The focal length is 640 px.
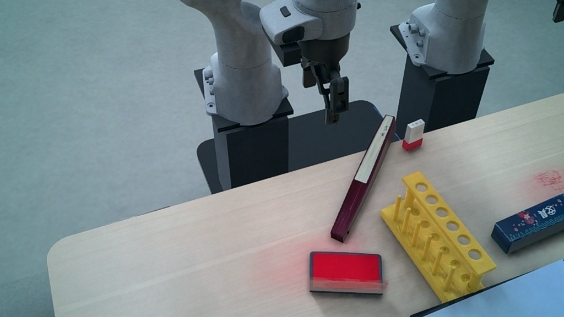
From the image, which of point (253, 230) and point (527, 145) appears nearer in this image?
point (253, 230)

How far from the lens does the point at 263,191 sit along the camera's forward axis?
125.1cm

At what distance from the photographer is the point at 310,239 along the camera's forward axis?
1.17 m

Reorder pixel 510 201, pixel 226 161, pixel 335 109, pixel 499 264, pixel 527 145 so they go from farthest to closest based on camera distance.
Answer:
pixel 226 161 → pixel 527 145 → pixel 510 201 → pixel 499 264 → pixel 335 109

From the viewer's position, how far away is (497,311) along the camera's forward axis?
1053 mm

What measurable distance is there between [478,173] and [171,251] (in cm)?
61.8

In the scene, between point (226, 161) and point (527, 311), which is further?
point (226, 161)

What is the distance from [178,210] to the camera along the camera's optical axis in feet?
4.01

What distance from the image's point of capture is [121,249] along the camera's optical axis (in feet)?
3.81

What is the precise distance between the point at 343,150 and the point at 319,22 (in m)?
1.21

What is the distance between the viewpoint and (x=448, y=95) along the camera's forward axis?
4.990 feet

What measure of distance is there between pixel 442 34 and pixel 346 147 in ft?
2.23

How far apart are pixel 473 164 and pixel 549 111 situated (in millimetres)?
250

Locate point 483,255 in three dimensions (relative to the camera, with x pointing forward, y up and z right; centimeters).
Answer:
(104.1, -15.7, 32.6)

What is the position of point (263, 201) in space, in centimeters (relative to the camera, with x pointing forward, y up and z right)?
(123.4, -8.3, -3.5)

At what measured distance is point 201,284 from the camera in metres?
1.11

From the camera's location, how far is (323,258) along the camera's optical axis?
113.5cm
